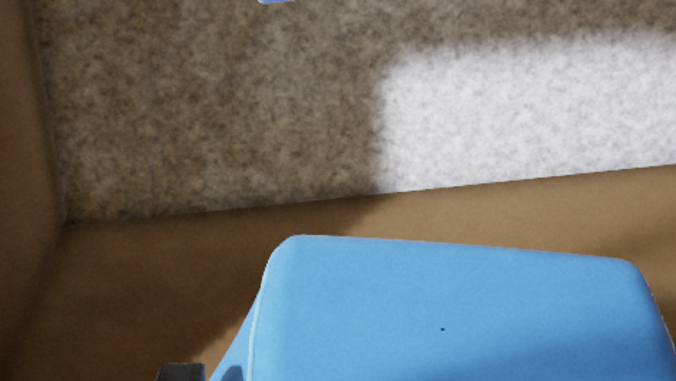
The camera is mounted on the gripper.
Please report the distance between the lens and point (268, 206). Estimated at 40.4 centimeters.
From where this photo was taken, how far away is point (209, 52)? It's about 38.1 centimeters away.
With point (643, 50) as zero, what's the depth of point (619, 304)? I'd say -21.7 centimeters.
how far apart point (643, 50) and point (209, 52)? approx 14.1 centimeters
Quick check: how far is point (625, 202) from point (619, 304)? Approximately 21.6 centimeters.
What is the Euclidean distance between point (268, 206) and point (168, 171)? Roughly 3.7 centimeters in a straight line.
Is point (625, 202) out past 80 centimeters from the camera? Nope.
